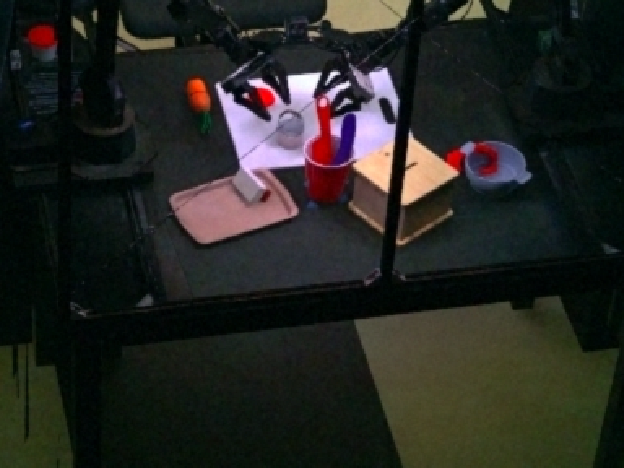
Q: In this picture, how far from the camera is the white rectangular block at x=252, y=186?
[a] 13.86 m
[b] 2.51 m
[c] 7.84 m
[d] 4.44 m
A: [d] 4.44 m
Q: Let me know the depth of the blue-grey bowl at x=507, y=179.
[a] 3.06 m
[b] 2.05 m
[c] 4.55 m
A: [c] 4.55 m
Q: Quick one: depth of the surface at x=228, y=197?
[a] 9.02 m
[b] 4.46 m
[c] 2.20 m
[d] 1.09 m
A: [b] 4.46 m
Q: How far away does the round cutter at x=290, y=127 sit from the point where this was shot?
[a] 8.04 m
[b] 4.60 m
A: [b] 4.60 m
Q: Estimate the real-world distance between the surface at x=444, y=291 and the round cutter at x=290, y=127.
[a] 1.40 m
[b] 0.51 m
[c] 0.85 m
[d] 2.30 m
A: [b] 0.51 m
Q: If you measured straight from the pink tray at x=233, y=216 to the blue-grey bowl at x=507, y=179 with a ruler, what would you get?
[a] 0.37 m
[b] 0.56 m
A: [b] 0.56 m
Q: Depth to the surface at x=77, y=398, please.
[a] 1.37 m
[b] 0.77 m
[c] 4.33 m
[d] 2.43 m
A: [c] 4.33 m
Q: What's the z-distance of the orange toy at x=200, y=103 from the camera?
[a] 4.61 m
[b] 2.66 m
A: [a] 4.61 m
